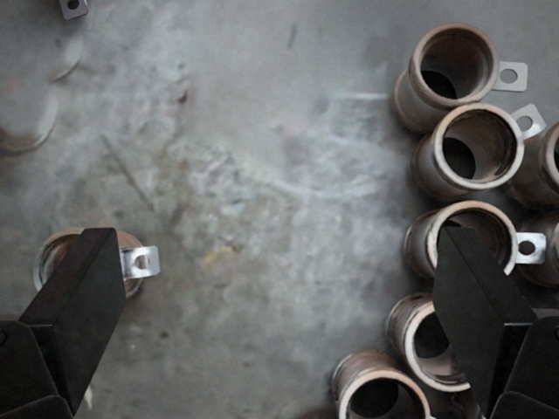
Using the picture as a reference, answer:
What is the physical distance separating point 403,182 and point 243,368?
0.196 meters

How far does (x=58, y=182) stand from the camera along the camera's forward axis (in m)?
0.441

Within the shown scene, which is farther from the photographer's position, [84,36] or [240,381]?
[84,36]

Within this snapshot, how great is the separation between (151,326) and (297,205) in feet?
0.498

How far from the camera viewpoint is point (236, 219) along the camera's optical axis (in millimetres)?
432

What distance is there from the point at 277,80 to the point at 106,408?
29.7 cm

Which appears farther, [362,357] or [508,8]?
[508,8]

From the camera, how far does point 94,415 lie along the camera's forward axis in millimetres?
425

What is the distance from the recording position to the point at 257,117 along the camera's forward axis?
438 millimetres

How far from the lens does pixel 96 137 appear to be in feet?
1.451

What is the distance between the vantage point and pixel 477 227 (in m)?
0.383

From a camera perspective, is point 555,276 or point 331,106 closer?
point 555,276

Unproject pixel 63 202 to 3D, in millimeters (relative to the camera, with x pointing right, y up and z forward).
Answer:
(-178, 5, 439)

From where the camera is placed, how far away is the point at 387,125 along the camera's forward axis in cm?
43.3

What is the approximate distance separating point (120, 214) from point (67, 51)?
0.476ft

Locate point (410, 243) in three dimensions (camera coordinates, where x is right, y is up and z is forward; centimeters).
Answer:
(10.0, -2.6, 41.0)

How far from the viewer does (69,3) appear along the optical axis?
0.452 meters
